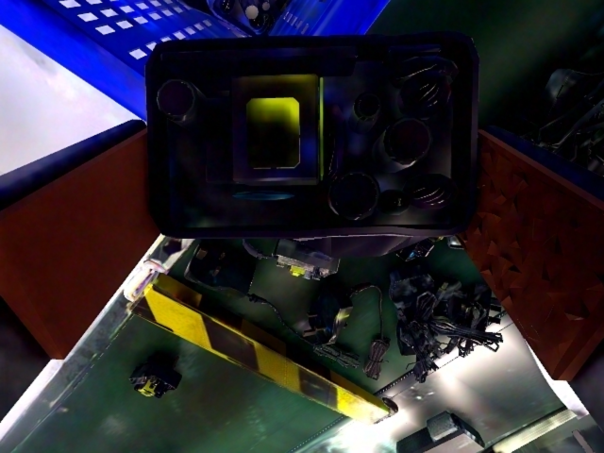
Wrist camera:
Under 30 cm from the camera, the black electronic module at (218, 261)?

no

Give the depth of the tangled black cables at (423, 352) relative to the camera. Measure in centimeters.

~42.1 cm

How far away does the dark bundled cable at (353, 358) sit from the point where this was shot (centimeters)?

~48.0 cm

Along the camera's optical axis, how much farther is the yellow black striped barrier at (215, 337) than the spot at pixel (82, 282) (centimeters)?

~37.0 cm

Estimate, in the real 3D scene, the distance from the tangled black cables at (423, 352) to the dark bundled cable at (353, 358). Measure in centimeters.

~10.6 cm

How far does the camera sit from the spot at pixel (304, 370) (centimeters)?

~47.0 cm

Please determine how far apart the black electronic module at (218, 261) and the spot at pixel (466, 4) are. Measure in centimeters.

~34.4 cm

